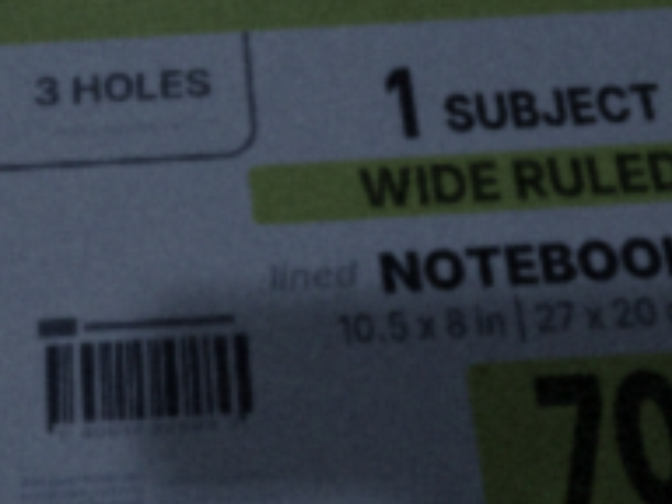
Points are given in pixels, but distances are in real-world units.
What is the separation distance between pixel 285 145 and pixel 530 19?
0.052 meters

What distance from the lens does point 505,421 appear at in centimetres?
18.7

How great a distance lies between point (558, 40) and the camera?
0.699ft

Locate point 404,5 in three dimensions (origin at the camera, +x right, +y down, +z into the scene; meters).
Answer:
(0.012, -0.045, 0.212)

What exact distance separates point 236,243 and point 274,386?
25 millimetres

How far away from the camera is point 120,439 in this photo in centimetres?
17.8

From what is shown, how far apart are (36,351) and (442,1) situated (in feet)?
0.320

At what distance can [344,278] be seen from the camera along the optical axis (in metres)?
0.192

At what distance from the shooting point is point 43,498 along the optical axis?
0.173 meters

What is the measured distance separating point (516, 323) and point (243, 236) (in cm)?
4.7

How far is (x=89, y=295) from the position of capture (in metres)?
0.186

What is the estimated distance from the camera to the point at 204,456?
179mm

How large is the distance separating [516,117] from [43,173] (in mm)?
84

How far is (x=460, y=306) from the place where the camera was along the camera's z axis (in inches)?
7.60

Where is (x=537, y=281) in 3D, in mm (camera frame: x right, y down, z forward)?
(33, 5, 196)

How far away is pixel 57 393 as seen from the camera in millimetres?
179

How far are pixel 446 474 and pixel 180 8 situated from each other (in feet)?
0.311

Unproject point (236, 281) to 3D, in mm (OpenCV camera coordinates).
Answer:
(-17, 5, 190)
